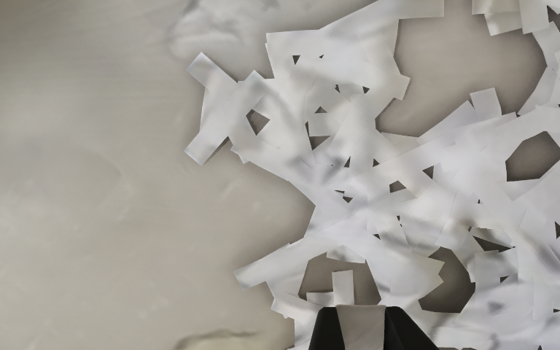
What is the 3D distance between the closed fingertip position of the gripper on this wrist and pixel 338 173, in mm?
43

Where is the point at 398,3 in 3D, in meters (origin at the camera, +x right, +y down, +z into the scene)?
(0.029, -0.042, 0.154)

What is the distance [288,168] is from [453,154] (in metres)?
0.041

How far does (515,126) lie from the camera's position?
153 mm

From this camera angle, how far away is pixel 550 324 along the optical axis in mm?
161

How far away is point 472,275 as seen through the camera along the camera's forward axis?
0.161m

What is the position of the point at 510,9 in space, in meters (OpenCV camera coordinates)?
(0.056, -0.040, 0.152)

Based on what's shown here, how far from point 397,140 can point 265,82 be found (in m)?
0.036

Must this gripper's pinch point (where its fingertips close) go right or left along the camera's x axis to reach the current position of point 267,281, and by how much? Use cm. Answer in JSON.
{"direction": "left", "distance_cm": 2.0}

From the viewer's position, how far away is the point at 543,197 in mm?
155

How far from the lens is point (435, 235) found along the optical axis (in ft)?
0.522

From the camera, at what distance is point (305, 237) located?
161 millimetres

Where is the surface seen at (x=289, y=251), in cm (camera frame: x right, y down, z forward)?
(0.3, 2.0, 16.1)

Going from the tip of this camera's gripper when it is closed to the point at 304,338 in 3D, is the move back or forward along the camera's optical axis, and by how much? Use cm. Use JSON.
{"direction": "forward", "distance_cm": 3.4}

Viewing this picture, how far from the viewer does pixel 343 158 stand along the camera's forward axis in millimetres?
158

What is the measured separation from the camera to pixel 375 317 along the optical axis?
12.7cm

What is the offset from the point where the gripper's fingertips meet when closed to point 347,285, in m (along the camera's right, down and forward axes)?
(0.001, -0.003, 0.033)

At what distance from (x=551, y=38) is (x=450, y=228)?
0.053 meters

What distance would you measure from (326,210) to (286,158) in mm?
17

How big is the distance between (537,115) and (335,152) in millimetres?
50

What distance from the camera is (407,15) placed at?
0.154m
